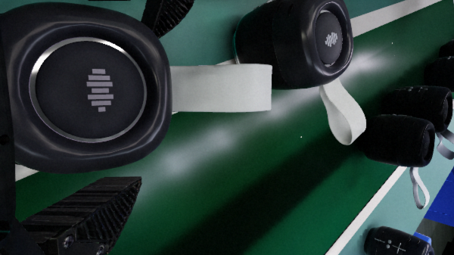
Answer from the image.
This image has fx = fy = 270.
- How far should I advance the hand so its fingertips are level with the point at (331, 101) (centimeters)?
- To be level with the point at (331, 101), the gripper must still advance 16.6 cm.
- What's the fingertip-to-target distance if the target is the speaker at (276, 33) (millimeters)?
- Distance from the claw tips to the speaker at (276, 33) is estimated at 184 mm.
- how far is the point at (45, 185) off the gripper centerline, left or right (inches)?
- The off-center distance of the point at (45, 185) from the gripper centerline is 5.0 in left.
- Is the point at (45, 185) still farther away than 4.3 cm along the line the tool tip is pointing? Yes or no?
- yes
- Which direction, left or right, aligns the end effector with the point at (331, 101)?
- With respect to the fingers, the point at (331, 101) is located on the right.
